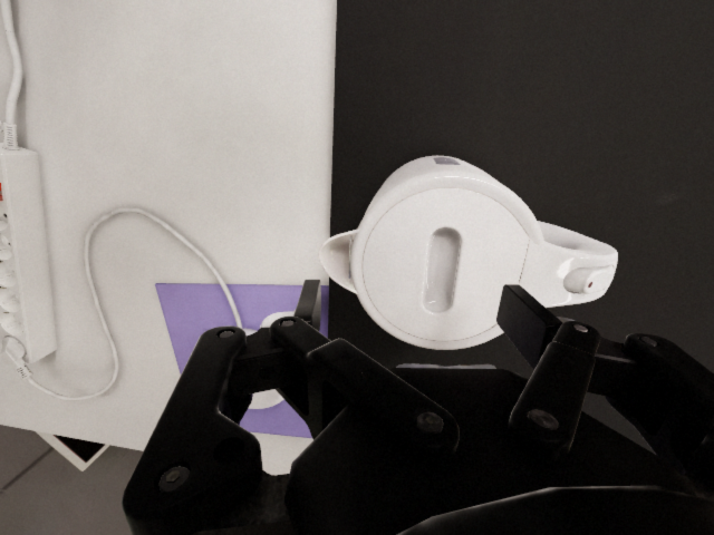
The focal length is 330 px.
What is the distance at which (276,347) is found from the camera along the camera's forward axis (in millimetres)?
107

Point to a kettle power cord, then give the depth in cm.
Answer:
(103, 322), 49.8 cm

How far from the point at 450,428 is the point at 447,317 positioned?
15.5 cm

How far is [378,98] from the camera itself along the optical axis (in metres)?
0.33

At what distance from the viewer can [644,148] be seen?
0.999 ft

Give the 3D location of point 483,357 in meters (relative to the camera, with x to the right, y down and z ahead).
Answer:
(0.155, 0.110, 0.403)

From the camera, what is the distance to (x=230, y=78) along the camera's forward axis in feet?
1.16

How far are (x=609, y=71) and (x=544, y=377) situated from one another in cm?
33.6

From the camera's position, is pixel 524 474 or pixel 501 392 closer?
pixel 524 474

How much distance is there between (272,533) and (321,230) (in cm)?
34.6

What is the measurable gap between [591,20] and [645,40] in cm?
4.8

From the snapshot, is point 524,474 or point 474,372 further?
point 474,372

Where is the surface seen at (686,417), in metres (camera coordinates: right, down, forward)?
(0.091, 0.041, 0.090)

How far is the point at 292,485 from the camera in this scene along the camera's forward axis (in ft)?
0.21

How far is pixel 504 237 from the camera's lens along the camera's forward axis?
0.20 metres

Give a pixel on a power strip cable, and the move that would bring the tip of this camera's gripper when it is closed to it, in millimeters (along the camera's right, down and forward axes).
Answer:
(15, 55), offset (-416, -253, 205)

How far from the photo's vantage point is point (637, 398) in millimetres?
109

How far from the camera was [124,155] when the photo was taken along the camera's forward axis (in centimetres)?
40.5

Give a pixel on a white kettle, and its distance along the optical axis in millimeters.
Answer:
(414,234), 201 millimeters
